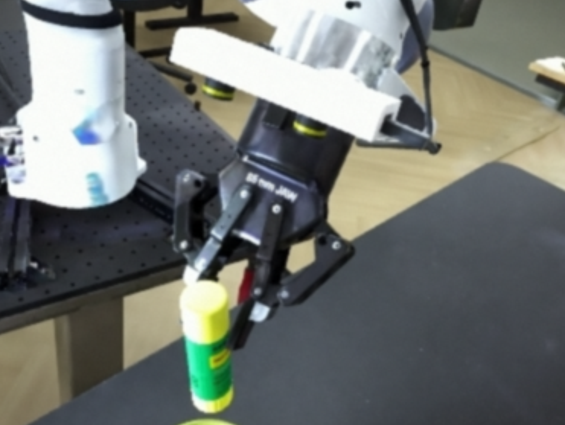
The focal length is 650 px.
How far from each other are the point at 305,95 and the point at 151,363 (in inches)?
19.90

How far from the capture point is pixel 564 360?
2.785ft

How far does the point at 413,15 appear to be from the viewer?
16.38 inches

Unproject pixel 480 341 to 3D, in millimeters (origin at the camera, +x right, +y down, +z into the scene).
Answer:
(267, 174, 859)

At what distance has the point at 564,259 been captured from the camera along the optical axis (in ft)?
3.426

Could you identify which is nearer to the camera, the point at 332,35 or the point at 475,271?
the point at 332,35

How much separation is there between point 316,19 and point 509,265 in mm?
721

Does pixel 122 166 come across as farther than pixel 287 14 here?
Yes

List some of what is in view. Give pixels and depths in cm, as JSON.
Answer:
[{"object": "glue stick", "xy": [204, 381], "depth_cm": 46.1}]

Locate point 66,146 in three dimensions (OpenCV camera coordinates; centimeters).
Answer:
(-27.1, -8.3, 82.8)

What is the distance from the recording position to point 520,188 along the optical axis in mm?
1227

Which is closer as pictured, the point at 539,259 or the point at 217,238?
the point at 217,238

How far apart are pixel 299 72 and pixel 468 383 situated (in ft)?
1.885

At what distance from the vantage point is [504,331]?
2.894 feet

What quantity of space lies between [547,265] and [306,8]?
0.767 m

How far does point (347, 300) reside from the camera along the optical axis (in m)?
0.895

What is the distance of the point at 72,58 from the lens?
76.3cm

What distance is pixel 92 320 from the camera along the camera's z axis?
0.943 metres
